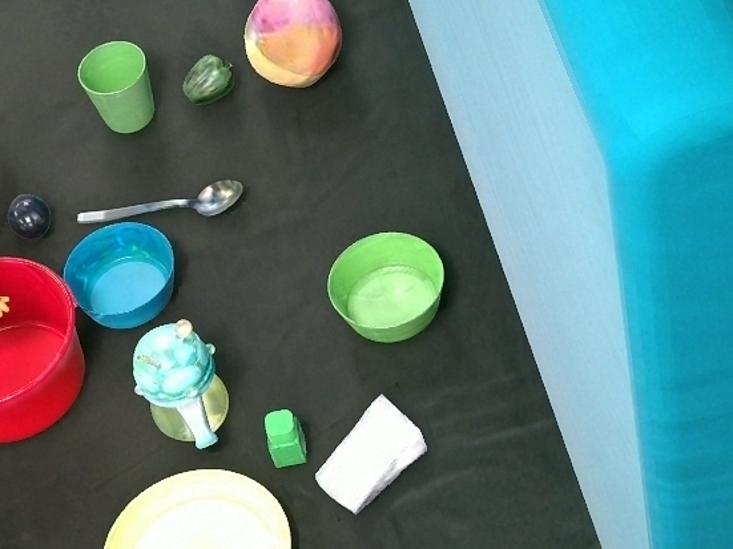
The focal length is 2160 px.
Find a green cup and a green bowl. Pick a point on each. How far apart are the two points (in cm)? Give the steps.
Green cup: at (125, 107), depth ≈ 232.3 cm
Green bowl: at (385, 274), depth ≈ 218.6 cm
Offset across the image ≈ 32.6 cm
Depth offset = 232.3 − 218.6 = 13.7 cm
Straight-line distance = √(offset across the image² + depth offset²) = √(32.6² + 13.7²) = 35.4 cm
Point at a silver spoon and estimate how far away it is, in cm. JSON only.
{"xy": [232, 189], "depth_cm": 228.2}
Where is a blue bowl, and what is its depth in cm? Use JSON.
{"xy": [139, 265], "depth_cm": 225.9}
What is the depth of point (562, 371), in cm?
148.3
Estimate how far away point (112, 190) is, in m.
2.330
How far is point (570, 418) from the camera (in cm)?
153.6
